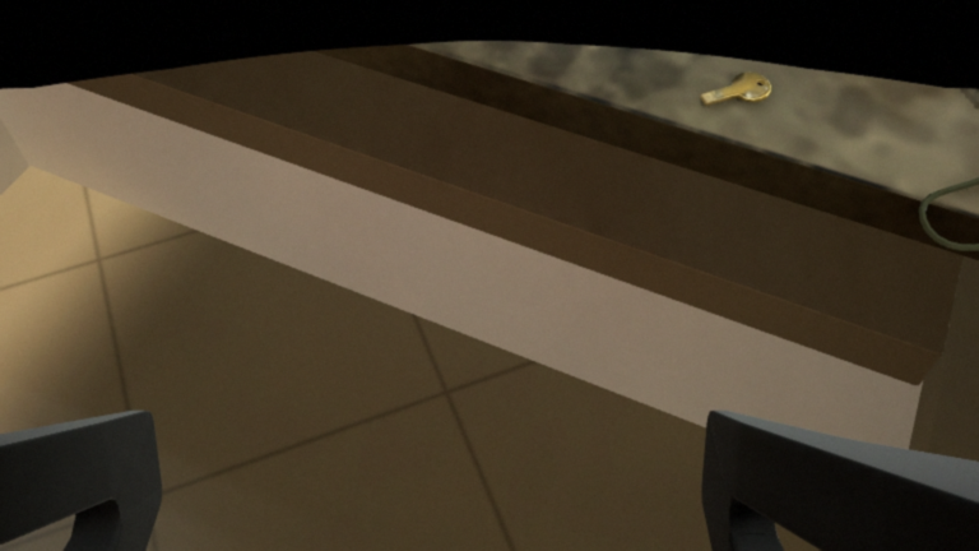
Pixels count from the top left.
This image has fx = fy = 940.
**Question:** Sideways adjustment for the small brass key?
**Answer:** 12.6 centimetres right

**Question:** Suppose you drive the end effector forward by 20 centimetres. Would you still come up short of the small brass key? (yes/no)
**Answer:** yes

**Question:** In the camera on the hand, the small brass key is how much up or down from the gripper center line?
**Answer:** 1.1 centimetres up

